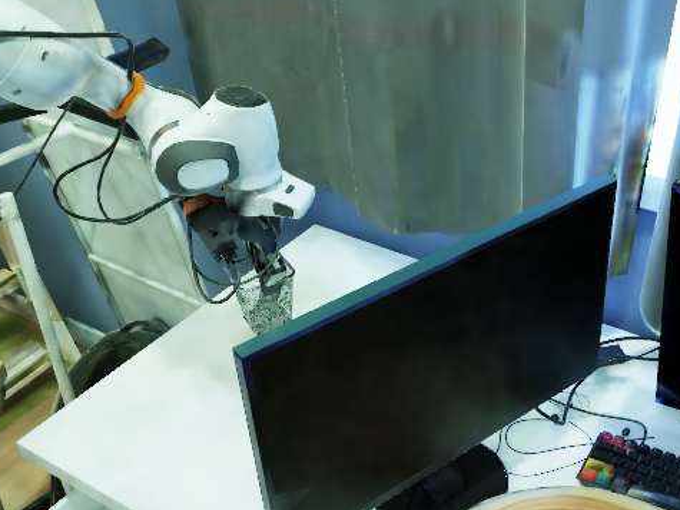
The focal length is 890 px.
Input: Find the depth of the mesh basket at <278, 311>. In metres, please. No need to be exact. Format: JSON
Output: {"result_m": 1.6}
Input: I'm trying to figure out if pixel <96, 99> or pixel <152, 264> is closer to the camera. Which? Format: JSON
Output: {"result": "pixel <96, 99>"}
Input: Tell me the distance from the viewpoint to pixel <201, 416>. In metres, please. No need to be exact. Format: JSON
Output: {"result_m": 1.4}
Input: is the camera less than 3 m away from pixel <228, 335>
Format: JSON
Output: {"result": true}
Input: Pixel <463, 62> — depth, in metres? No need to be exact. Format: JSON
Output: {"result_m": 1.4}
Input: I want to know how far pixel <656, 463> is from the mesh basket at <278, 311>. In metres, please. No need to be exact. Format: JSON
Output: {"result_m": 0.7}
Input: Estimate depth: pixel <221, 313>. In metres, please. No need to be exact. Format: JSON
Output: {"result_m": 1.7}
